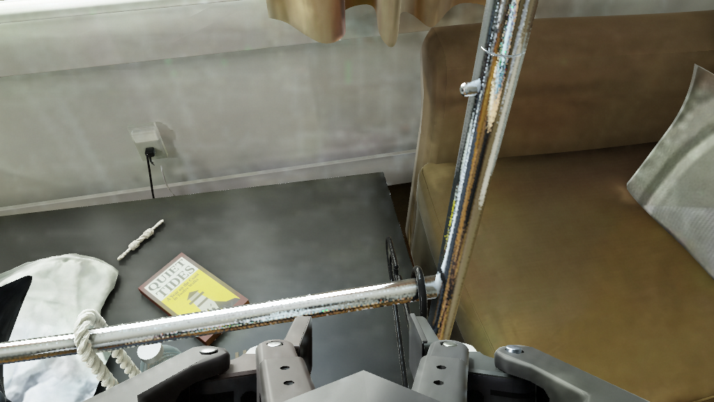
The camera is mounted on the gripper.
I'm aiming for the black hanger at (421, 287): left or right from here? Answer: right
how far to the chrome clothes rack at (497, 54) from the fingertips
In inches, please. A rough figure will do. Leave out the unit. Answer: 6
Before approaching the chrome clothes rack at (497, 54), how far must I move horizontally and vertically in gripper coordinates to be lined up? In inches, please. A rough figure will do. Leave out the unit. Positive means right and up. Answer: [+3, +5]
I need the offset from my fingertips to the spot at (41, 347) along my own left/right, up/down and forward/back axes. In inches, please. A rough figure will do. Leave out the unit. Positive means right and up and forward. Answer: [-10, -2, +7]
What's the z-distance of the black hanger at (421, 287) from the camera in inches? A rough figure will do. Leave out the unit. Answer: 16
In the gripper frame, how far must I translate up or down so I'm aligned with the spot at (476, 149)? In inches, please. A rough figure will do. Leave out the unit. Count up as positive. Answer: +3
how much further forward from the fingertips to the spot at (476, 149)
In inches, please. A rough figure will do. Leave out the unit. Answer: 4
